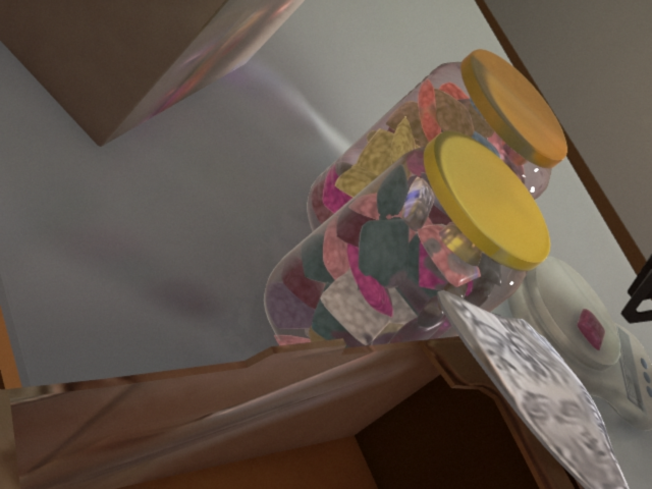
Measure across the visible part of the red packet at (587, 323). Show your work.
Physical size ~ 3.5 cm
Endpoints: (580, 314), (602, 342)
Apparent size = sqrt((602 - 580)**2 + (342 - 314)**2) = 36 px
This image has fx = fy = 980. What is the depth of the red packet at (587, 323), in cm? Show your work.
Distance = focal length * physical size / apparent size = 980 * 3.5 / 36 = 95.3 cm
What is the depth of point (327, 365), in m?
0.54
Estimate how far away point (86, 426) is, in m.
0.44
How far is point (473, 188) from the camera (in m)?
0.67
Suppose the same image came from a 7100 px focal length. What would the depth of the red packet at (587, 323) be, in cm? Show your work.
Distance = focal length * physical size / apparent size = 7100 * 3.5 / 36 = 690.3 cm
